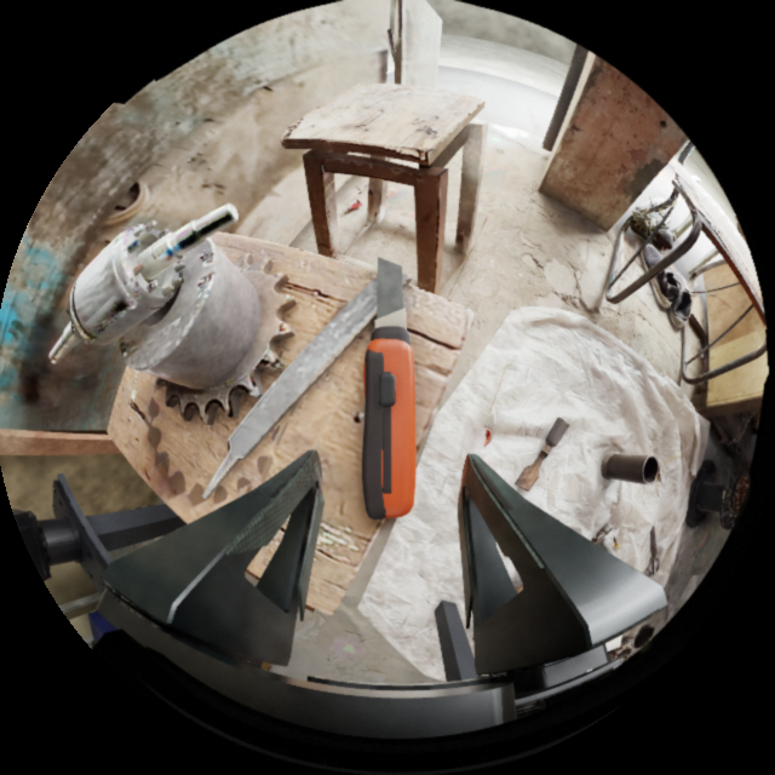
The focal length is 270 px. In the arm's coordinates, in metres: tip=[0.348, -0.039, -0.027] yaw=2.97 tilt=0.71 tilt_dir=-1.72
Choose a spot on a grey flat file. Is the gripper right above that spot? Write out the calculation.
Grey flat file: pixel (265, 418)
Spot straight below the gripper: (394, 458)
Gap right in the picture ~ -0.089 m
Gap up in the picture ~ 0.020 m
Picture right, in the arm's axes = (cos(yaw), sin(yaw)) = (cos(2.97), sin(2.97)) = (-0.985, 0.171)
Picture up, in the arm's axes = (-sin(yaw), cos(yaw)) = (-0.171, -0.985)
Move = gap right * picture right + gap up * picture up = -0.089 * (-0.985, 0.171) + 0.020 * (-0.171, -0.985) = (0.084, -0.035) m
New position = tip + move = (0.348, -0.039) + (0.084, -0.035) = (0.432, -0.074) m
Length of the move = sqrt(0.084**2 + (-0.035)**2) = 0.091 m
Lined up (within 0.02 m)? 0.091 >= 0.02, so no
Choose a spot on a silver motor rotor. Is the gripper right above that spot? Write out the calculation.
Silver motor rotor: pixel (119, 277)
Spot straight below the gripper: (394, 458)
Gap right in the picture ~ -0.131 m
Gap up in the picture ~ 0.074 m
Picture right, in the arm's axes = (cos(yaw), sin(yaw)) = (cos(2.97), sin(2.97)) = (-0.985, 0.171)
Picture up, in the arm's axes = (-sin(yaw), cos(yaw)) = (-0.171, -0.985)
Move = gap right * picture right + gap up * picture up = -0.131 * (-0.985, 0.171) + 0.074 * (-0.171, -0.985) = (0.116, -0.095) m
New position = tip + move = (0.348, -0.039) + (0.116, -0.095) = (0.464, -0.134) m
Length of the move = sqrt(0.116**2 + (-0.095)**2) = 0.150 m
Lined up (within 0.02 m)? 0.150 >= 0.02, so no
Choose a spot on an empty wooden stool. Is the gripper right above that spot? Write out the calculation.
Empty wooden stool: pixel (386, 122)
Spot straight below the gripper: (394, 458)
Gap right in the picture ~ -0.016 m
Gap up in the picture ~ 0.431 m
Picture right, in the arm's axes = (cos(yaw), sin(yaw)) = (cos(2.97), sin(2.97)) = (-0.985, 0.171)
Picture up, in the arm's axes = (-sin(yaw), cos(yaw)) = (-0.171, -0.985)
Move = gap right * picture right + gap up * picture up = -0.016 * (-0.985, 0.171) + 0.431 * (-0.171, -0.985) = (-0.058, -0.427) m
New position = tip + move = (0.348, -0.039) + (-0.058, -0.427) = (0.290, -0.466) m
Length of the move = sqrt((-0.058)**2 + (-0.427)**2) = 0.431 m
Lined up (within 0.02 m)? 0.431 >= 0.02, so no
